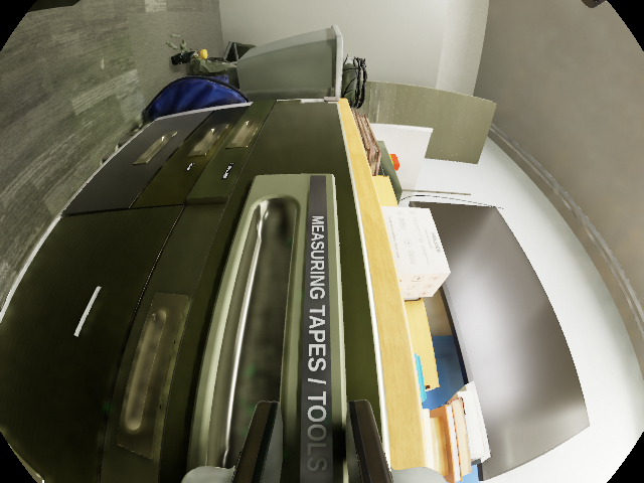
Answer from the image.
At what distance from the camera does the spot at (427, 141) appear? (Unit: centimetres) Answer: 138.2 cm
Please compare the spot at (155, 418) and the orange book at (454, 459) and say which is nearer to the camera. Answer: The spot at (155, 418)
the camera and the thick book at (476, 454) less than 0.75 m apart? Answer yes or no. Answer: Yes
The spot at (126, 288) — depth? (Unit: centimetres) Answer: 29.0 cm
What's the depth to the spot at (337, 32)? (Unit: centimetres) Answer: 78.8 cm
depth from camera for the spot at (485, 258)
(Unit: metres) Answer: 1.150 m
